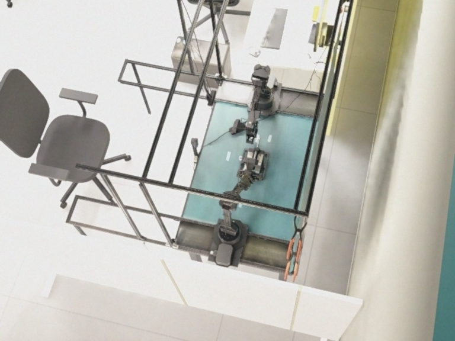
Is the keyboard at (275,22) more than 0.06 metres in width? True or false? true
So how far is the monitor at (320,34) from the keyboard at (275,22) in meters? 0.38 metres
How far is the keyboard at (275,22) from me, looking through this camera in meters? 4.41 metres
